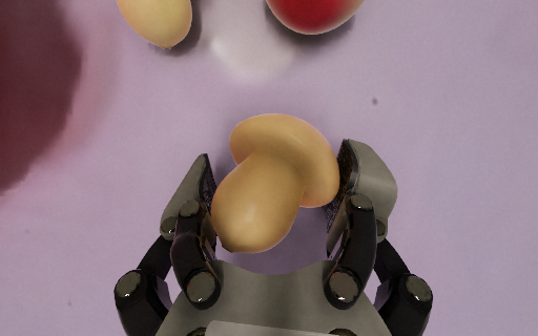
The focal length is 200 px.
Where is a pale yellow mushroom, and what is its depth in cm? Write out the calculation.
Position in the image: (303, 166)
Edges: (212, 220), (321, 133)
Apparent span = sqrt((321 - 212)^2 + (220 - 133)^2) = 139 px
Physical span ≈ 6.3 cm
Depth = focal length * physical span / apparent span = 200 * 6.3 / 139 = 9.1 cm
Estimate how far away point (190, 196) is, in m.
0.098
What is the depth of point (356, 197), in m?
0.080
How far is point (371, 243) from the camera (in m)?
0.067
